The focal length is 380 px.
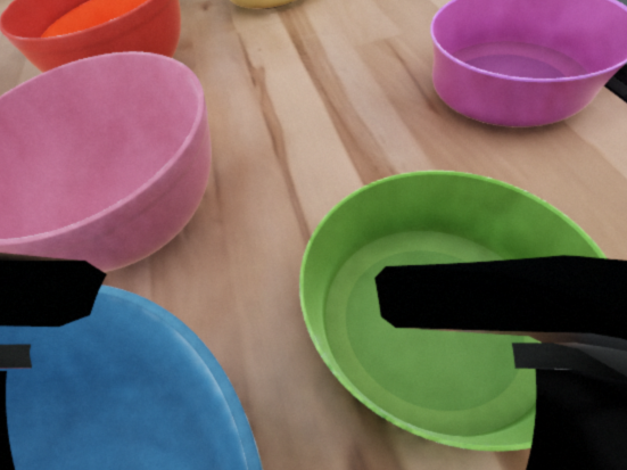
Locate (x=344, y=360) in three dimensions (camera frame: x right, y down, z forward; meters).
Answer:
(0.013, 0.058, 0.177)

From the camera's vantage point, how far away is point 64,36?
9.84 inches

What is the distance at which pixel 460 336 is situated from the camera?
183mm

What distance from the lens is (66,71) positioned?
0.227m

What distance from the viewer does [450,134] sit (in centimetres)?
26.6

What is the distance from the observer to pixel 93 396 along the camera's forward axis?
14.9cm

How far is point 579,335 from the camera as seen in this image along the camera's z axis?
0.050ft

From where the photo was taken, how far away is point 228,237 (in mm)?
230

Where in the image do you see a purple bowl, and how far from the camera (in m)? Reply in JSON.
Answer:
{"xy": [495, 34], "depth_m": 0.306}

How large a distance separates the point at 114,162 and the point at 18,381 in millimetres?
168

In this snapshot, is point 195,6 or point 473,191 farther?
point 195,6

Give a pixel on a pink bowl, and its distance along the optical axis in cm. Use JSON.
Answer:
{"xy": [140, 165], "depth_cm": 26.1}

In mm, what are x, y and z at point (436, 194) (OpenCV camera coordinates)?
(60, -20, 193)

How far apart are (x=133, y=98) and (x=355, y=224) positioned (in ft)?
0.584

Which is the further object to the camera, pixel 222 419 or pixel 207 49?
pixel 207 49

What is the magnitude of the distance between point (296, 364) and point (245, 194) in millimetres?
119

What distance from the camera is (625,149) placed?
9.66 inches

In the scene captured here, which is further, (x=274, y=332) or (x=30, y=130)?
(x=30, y=130)

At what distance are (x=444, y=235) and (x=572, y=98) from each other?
11.6 cm
